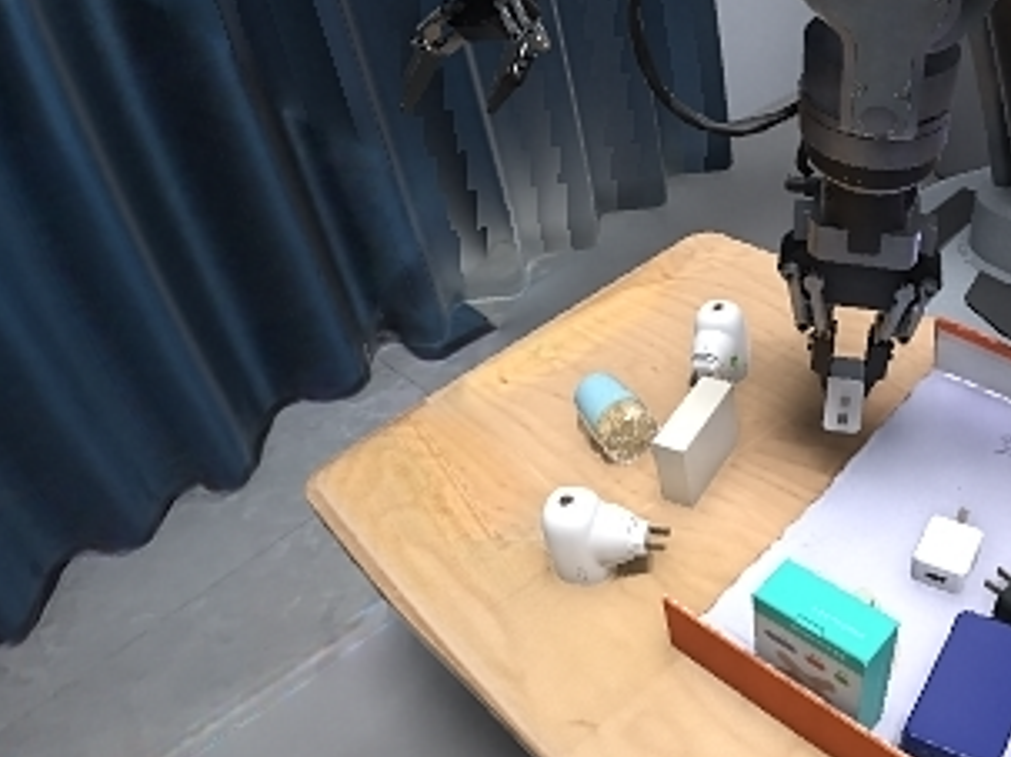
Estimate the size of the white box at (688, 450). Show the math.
True size ≈ 8.4 cm
Opposite edges: (660, 491), (733, 389)
Size in pixels = √((733 − 660)² + (491 − 389)²) = 125 px
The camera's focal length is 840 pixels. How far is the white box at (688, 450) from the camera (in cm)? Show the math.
Distance from the camera = focal length × true size ÷ size in pixels = 840 × 8.4 ÷ 125 = 56.4 cm
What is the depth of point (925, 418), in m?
0.558
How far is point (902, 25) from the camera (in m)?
0.278
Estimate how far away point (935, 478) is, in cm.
51.5
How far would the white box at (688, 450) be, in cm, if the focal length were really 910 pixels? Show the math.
Distance from the camera = focal length × true size ÷ size in pixels = 910 × 8.4 ÷ 125 = 61.2 cm
